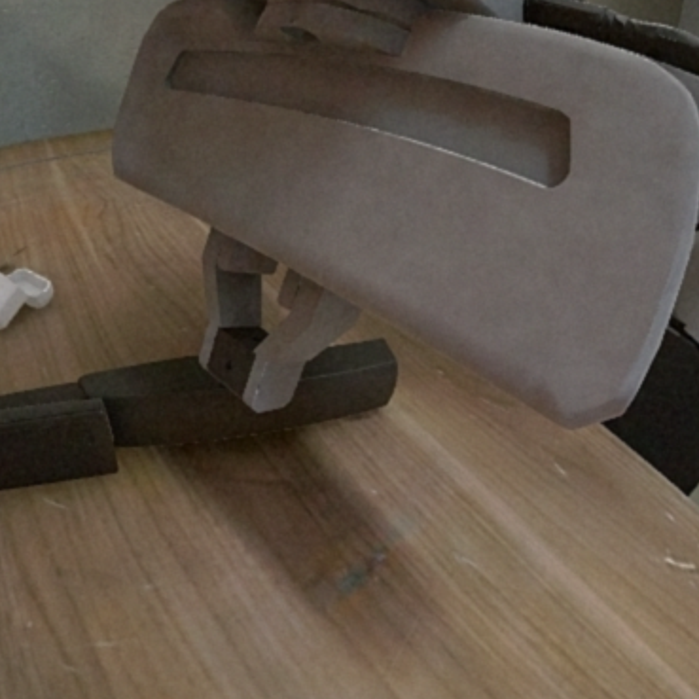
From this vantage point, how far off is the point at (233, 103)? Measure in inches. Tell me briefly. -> Roughly 5.1 inches.
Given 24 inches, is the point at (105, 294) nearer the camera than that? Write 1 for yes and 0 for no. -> 1
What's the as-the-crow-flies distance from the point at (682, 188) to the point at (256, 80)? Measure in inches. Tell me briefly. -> Roughly 4.5 inches.
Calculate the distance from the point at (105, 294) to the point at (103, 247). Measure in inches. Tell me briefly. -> ~3.5 inches
